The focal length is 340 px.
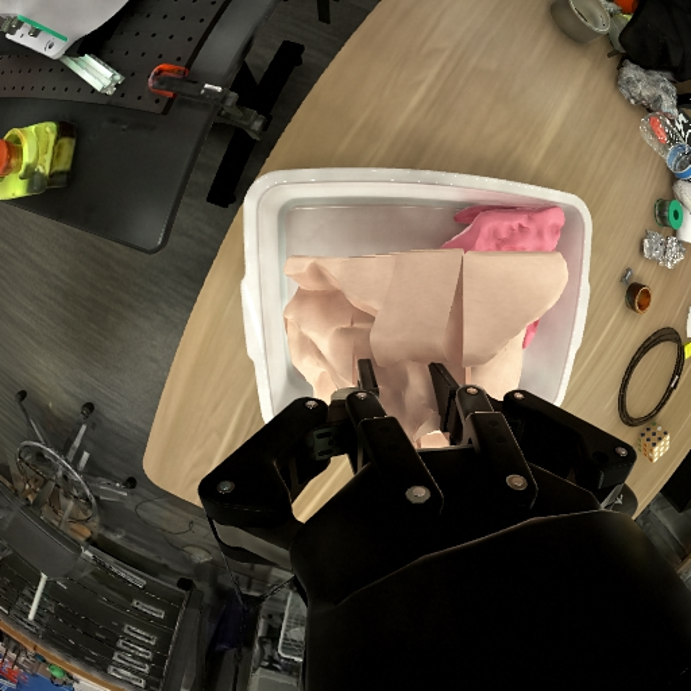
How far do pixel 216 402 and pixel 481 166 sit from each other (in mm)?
458

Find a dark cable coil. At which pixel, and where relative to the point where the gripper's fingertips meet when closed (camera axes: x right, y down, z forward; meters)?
(647, 348), offset (0.514, -0.009, 0.274)

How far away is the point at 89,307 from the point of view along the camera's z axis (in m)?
1.078

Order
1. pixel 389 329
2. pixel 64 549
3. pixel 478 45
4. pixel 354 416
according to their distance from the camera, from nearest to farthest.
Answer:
pixel 354 416
pixel 389 329
pixel 478 45
pixel 64 549

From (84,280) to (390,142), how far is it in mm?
1269

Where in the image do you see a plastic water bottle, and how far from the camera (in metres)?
(666, 141), 0.285 metres

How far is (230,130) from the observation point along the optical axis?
0.904 meters

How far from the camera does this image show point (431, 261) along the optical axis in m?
0.166

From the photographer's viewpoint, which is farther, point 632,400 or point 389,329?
point 632,400

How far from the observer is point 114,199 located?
29.9cm

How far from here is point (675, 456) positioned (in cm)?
58.7

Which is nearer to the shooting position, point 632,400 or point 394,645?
point 394,645

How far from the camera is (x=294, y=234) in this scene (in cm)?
37.1

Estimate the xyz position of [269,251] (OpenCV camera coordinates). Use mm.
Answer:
(-75, -92, 323)

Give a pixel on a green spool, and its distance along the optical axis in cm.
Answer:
[667,213], 34.4 cm

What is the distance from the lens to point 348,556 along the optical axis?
62 millimetres

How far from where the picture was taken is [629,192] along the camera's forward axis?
14.25 inches

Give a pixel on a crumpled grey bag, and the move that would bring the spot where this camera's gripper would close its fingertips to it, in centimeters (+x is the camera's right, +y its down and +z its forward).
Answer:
(632, 92), offset (41.0, -40.0, 11.2)

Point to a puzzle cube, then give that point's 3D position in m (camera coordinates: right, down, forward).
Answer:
(656, 444), at (0.640, 0.204, 0.477)

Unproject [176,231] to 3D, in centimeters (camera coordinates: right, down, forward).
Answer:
(-56.9, -38.3, 101.1)

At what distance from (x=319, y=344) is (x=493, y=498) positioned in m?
0.140

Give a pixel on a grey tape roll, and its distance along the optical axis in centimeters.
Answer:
[562, 23], 25.9 centimeters

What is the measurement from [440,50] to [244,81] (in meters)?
0.465
